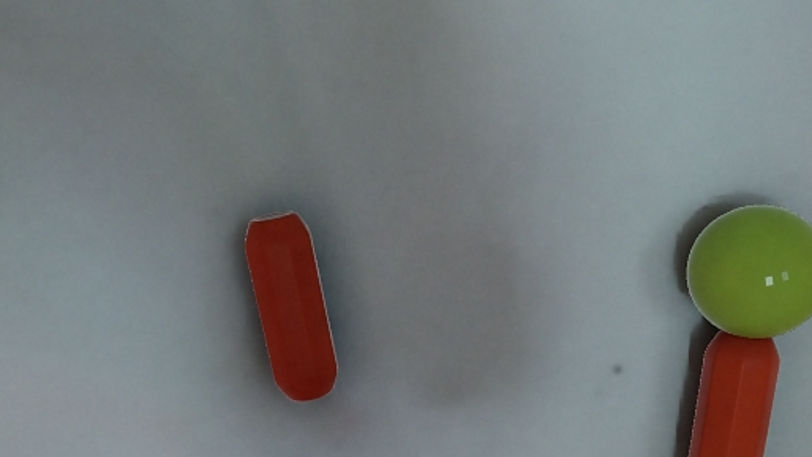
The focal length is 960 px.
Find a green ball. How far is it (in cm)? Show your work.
Location: (738, 272)
Opposite edges: (759, 205), (759, 338)
Apparent size = 338 - 205 = 133 px
Real size ≈ 3.4 cm
Distance = focal length * real size / apparent size = 960 * 3.4 / 133 = 24.5 cm
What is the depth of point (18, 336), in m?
0.272
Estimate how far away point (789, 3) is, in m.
0.249
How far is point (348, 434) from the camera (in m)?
0.280
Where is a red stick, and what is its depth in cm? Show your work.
Location: (297, 378)
Opposite edges: (271, 213), (313, 399)
Apparent size = sqrt((313 - 271)^2 + (399 - 213)^2) = 191 px
Real size ≈ 5.1 cm
Distance = focal length * real size / apparent size = 960 * 5.1 / 191 = 25.6 cm
